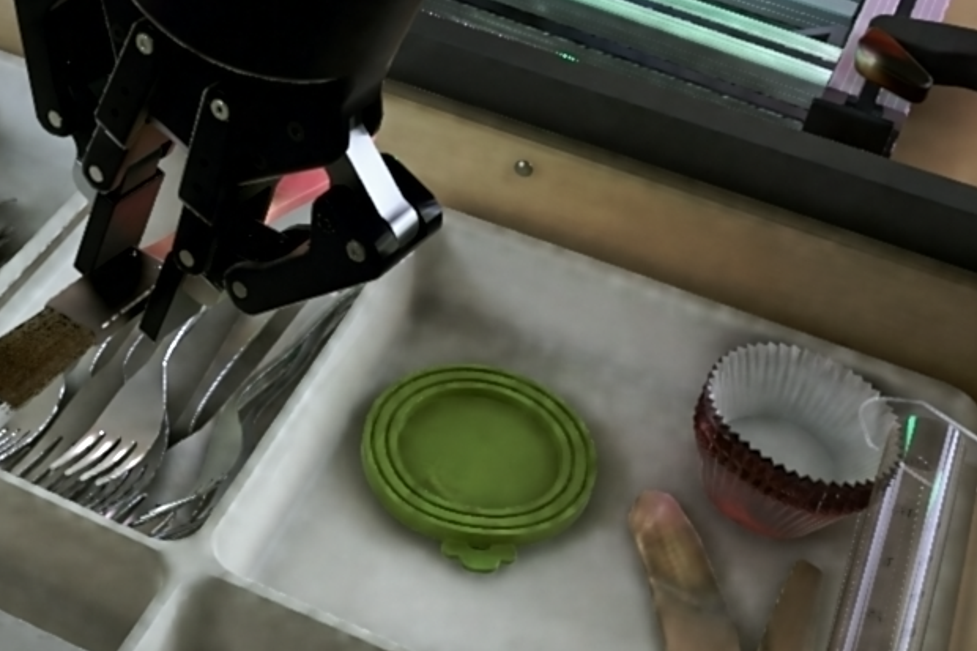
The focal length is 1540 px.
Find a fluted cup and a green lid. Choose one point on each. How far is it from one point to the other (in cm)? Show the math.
Fluted cup: pixel (779, 445), depth ≈ 62.0 cm
Green lid: pixel (494, 424), depth ≈ 64.0 cm
Offset across the image ≈ 11.2 cm
Depth offset = 64.0 - 62.0 = 2.0 cm
Straight-line distance = √(offset across the image² + depth offset²) = √(11.2² + 2.0²) = 11.4 cm
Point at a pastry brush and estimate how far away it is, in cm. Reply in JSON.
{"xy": [118, 286], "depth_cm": 44.5}
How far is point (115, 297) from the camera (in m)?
0.44
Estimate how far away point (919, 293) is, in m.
0.60
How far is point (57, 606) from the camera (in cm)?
56.4
